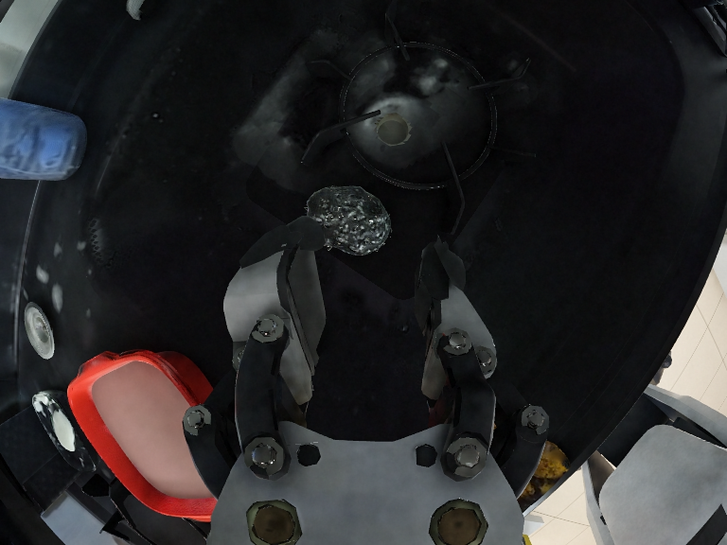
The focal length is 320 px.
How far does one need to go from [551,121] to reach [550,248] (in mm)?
132

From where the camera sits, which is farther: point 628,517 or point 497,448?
point 628,517

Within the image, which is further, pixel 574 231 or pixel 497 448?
pixel 574 231

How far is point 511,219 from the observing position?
26.0 centimetres

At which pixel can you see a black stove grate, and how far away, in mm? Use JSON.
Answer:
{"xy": [318, 141], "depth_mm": 232}

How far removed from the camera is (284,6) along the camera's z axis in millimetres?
199

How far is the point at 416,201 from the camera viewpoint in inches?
10.57

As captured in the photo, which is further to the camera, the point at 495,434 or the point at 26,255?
the point at 26,255

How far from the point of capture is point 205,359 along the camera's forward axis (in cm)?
20.0

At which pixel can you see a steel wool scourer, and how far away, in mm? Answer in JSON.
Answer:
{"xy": [364, 223], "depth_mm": 230}

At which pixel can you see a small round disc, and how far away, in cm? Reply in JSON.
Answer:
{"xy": [44, 338], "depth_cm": 19.5}

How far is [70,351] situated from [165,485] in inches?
5.74

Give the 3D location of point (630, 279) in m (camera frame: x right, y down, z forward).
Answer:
(0.188, 0.005, 0.173)

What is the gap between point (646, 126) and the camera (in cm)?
17.1

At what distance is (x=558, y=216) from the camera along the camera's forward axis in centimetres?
22.4

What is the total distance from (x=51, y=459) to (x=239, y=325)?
1.296 ft

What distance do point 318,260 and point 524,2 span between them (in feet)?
1.029

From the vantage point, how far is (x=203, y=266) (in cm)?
24.7

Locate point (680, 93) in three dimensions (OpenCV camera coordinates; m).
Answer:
(0.264, -0.149, 0.144)

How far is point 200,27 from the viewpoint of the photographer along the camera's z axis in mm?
164
